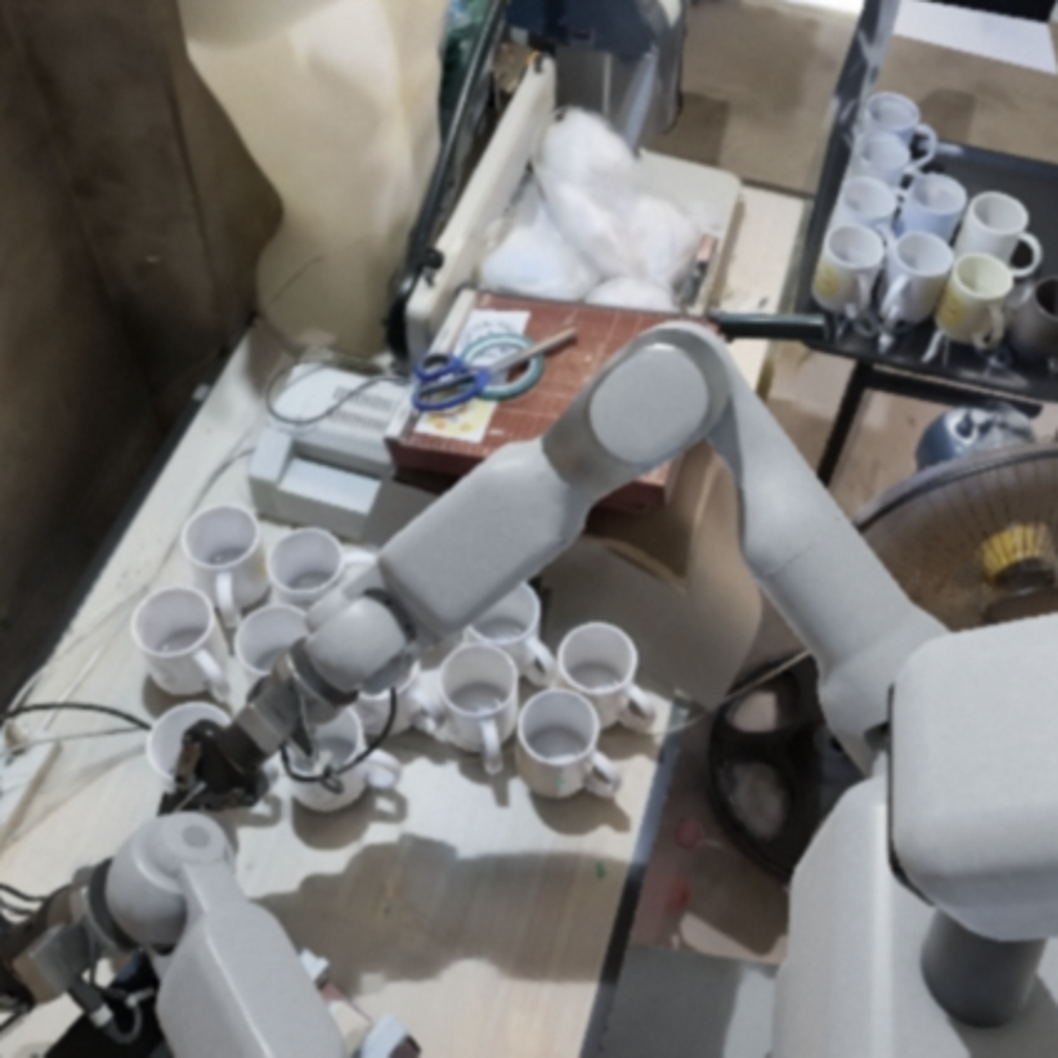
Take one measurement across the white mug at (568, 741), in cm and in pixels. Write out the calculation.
Physical size ≈ 11.3 cm
Endpoints: (568, 689), (568, 793)
Size in the image = 793 − 689 = 104 px
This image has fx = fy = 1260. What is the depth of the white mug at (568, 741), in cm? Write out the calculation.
Distance from the camera = focal length × physical size / size in the image = 1260 × 11.3 / 104 = 136.9 cm
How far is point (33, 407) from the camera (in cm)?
151.9
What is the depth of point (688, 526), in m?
1.439
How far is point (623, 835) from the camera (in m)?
1.342
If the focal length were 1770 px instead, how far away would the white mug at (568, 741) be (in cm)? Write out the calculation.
Distance from the camera = focal length × physical size / size in the image = 1770 × 11.3 / 104 = 192.3 cm
